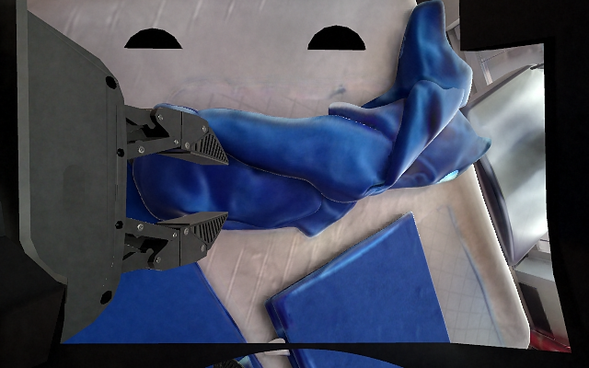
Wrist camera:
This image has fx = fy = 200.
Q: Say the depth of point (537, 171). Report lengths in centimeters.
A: 50.3 centimetres
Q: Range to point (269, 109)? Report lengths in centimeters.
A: 29.0 centimetres
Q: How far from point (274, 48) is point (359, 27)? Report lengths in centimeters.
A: 15.9 centimetres
